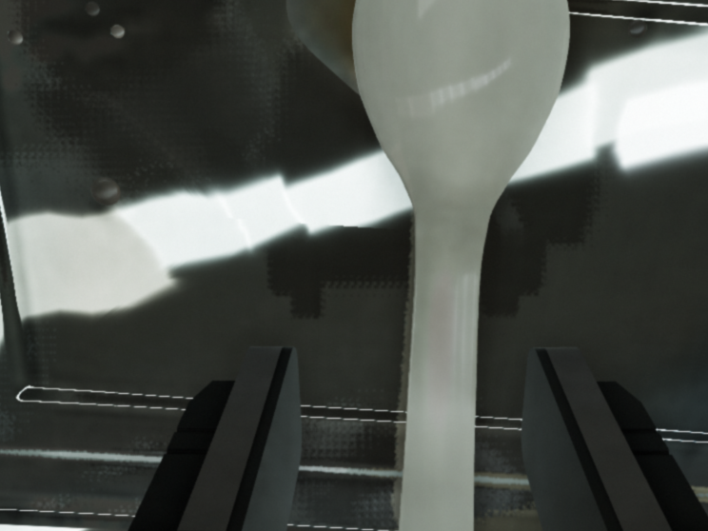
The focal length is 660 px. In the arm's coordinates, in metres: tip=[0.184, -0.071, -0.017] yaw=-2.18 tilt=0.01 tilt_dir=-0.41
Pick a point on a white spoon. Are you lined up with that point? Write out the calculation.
White spoon: pixel (435, 58)
Going straight down, the gripper lands at: (410, 359)
Error right in the picture ≈ 0.002 m
Error up in the picture ≈ 0.053 m
Picture right, in the arm's axes = (cos(yaw), sin(yaw)) = (cos(-2.18), sin(-2.18)) = (-0.572, -0.820)
Picture up, in the arm's axes = (-sin(yaw), cos(yaw)) = (0.820, -0.572)
Move = error right × picture right + error up × picture up = 0.002 × (-0.572, -0.820) + 0.053 × (0.820, -0.572) = (0.042, -0.032) m
Target = tip + move = (0.184, -0.071) + (0.042, -0.032) = (0.226, -0.103) m
Distance to move = √(0.042² + (-0.032)²) = 0.053 m
Lined up (within 0.02 m)? 0.053 ≥ 0.02, so no
